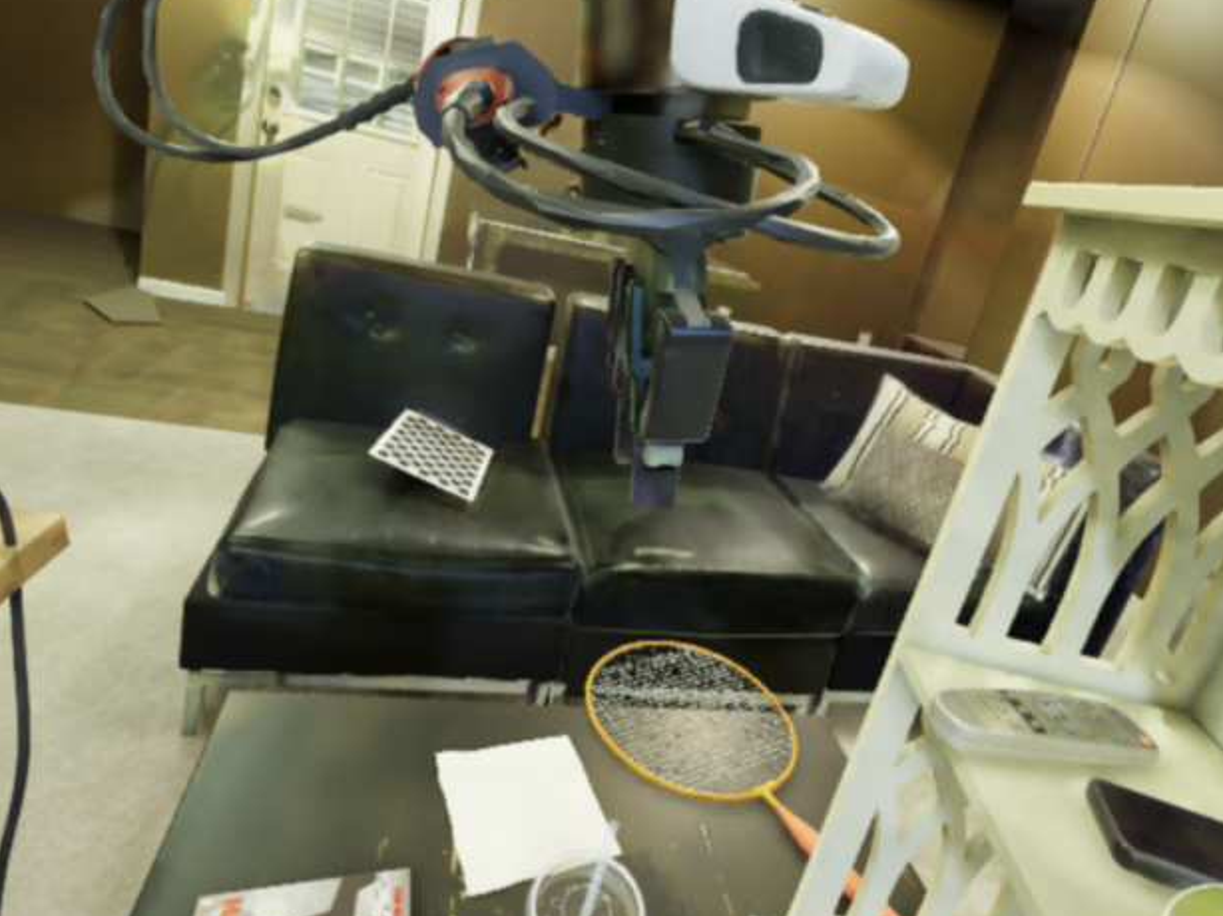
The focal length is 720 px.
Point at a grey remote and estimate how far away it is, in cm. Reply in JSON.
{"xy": [957, 711], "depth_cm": 43.8}
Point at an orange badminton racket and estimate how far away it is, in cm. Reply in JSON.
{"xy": [805, 831], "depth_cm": 82.3}
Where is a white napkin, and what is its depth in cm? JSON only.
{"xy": [496, 839], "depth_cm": 74.5}
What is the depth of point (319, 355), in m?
1.608
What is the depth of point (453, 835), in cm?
74.1
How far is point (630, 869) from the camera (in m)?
0.752
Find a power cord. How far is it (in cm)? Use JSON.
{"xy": [16, 594], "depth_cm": 53.8}
